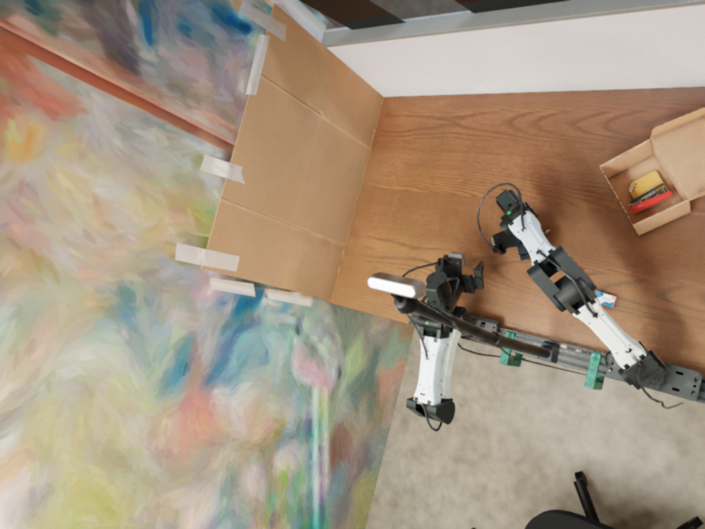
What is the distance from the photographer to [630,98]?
150.9cm

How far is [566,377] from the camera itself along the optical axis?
7.049 ft

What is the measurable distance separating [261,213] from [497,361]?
1.28 metres

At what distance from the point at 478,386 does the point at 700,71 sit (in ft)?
4.82

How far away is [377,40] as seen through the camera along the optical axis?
1.60m

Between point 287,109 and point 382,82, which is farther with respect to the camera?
point 382,82

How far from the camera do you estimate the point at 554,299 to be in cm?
116.2

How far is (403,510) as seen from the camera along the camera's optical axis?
2.43 m

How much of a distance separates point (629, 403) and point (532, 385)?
363 millimetres

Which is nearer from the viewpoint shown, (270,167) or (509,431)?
(270,167)

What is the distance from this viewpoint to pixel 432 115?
1881 mm

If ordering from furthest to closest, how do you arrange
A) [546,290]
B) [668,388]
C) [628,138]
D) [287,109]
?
[287,109] > [628,138] > [668,388] > [546,290]

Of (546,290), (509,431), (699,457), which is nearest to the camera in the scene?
(546,290)

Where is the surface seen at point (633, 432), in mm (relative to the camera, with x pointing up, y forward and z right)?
(-626, 1980, 1043)

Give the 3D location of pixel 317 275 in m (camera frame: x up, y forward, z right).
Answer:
(-0.038, 1.884, -0.123)

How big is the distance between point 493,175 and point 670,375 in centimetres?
76.2

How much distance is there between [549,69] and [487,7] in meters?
0.28

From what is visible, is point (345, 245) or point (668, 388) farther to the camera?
point (345, 245)

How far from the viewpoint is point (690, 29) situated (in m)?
1.20

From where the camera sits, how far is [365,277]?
6.244 feet

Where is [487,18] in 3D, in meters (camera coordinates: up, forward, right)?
(0.638, 1.381, 0.351)

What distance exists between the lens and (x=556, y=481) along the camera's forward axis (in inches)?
82.39

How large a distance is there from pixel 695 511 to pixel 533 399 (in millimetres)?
639
